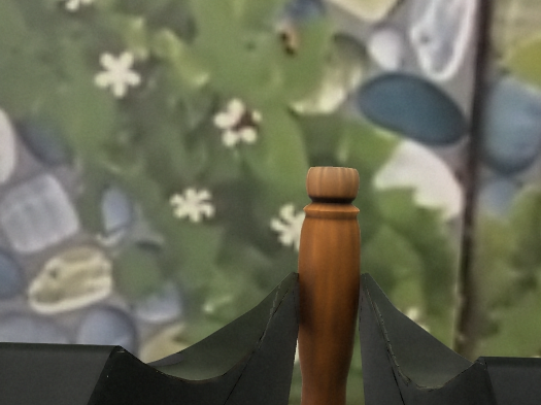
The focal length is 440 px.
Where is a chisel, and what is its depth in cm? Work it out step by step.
Location: (326, 317)
Edges: (298, 344), (354, 344)
Apparent size = 354 - 298 = 56 px
Real size: about 1.9 cm
Distance from the camera = focal length * real size / apparent size = 440 * 1.9 / 56 = 14.9 cm
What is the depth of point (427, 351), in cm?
8.1
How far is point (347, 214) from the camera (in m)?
0.14
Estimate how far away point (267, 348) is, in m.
0.09
